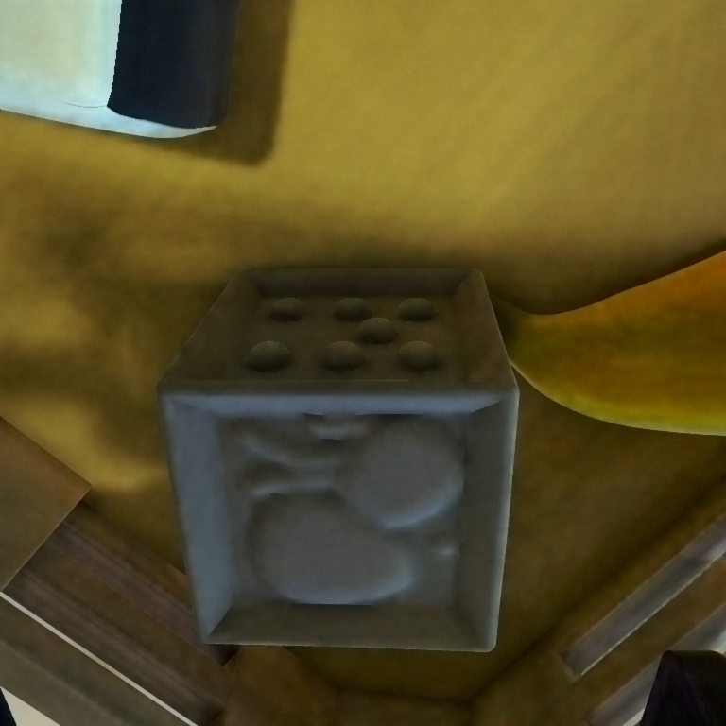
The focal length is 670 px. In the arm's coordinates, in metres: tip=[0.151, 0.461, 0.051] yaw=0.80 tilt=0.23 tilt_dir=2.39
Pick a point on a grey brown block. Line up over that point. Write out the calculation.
Grey brown block: at (358, 377)
Where the gripper would land: (337, 558)
Offset right in the picture ≈ 0.003 m
Offset up in the picture ≈ 0.031 m
Picture right, in the arm's axes = (cos(yaw), sin(yaw)) = (cos(0.80), sin(0.80)) = (0.697, 0.717)
Picture up, in the arm's axes = (-sin(yaw), cos(yaw)) = (-0.717, 0.697)
Move = offset right × picture right + offset up × picture up = 0.003 × (0.697, 0.717) + 0.031 × (-0.717, 0.697) = (-0.020, 0.024) m
Goal = tip + move = (0.151, 0.461) + (-0.020, 0.024) = (0.131, 0.485) m
Distance to move = √((-0.020)² + 0.024²) = 0.031 m
Already lined up (within 0.02 m)? 0.031 ≥ 0.02, so no
